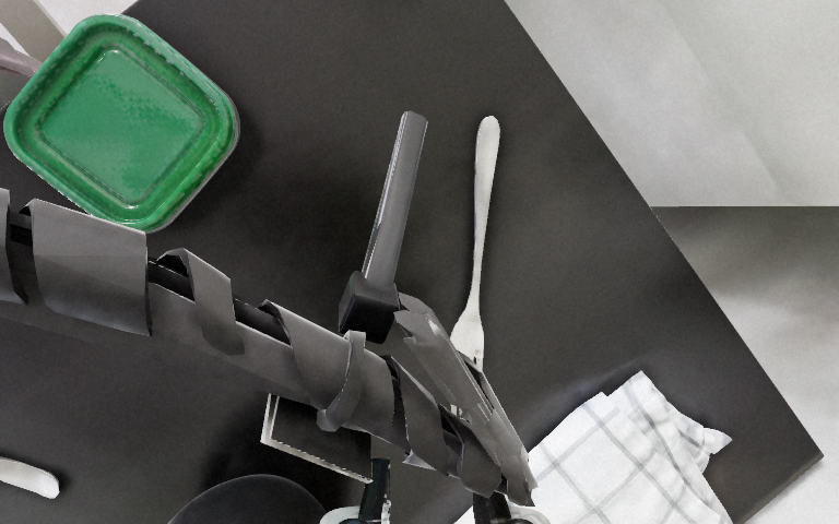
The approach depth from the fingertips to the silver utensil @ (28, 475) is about 9.6 cm.
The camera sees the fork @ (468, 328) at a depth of 30.6 cm.
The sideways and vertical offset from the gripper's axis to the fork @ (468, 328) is 2.6 cm to the right and 2.5 cm up.
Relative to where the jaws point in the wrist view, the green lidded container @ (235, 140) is 13.5 cm up.
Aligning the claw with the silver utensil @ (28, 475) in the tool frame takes 23.1 cm to the left and 5.5 cm down.
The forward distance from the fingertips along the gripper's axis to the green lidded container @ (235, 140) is 8.8 cm.
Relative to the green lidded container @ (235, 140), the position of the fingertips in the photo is lower.
